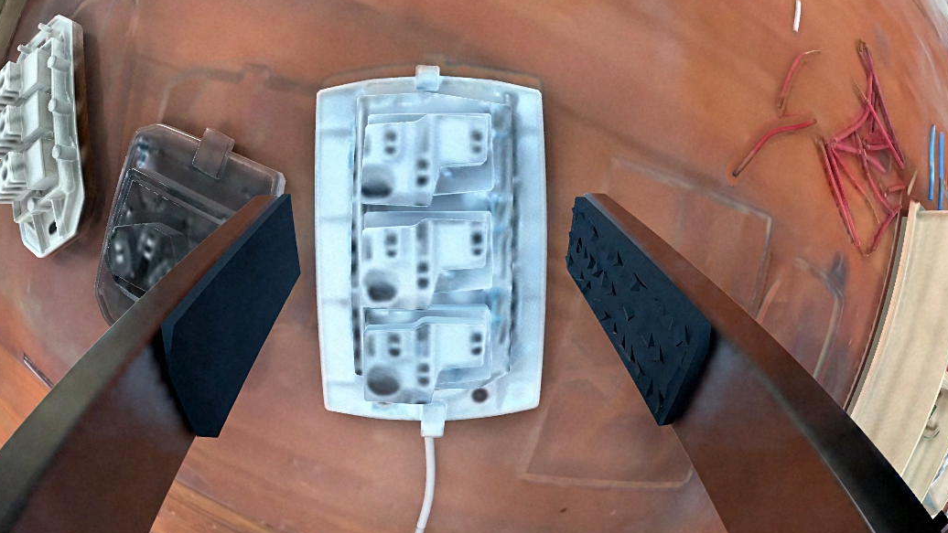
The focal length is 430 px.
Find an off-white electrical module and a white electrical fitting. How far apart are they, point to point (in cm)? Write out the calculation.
Off-white electrical module: pixel (34, 185), depth ≈ 11.6 cm
White electrical fitting: pixel (454, 298), depth ≈ 12.3 cm
Difference across the image ≈ 16.2 cm
Depth difference = 12.3 - 11.6 = 0.7 cm
Straight-line distance = sqrt(difference across the image^2 + depth difference^2) = sqrt(16.2^2 + 0.7^2) = 16.2 cm
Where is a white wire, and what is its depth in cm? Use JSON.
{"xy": [430, 474], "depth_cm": 14.1}
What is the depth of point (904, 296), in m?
0.128
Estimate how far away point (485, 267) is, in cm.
11.5
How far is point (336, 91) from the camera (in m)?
0.130
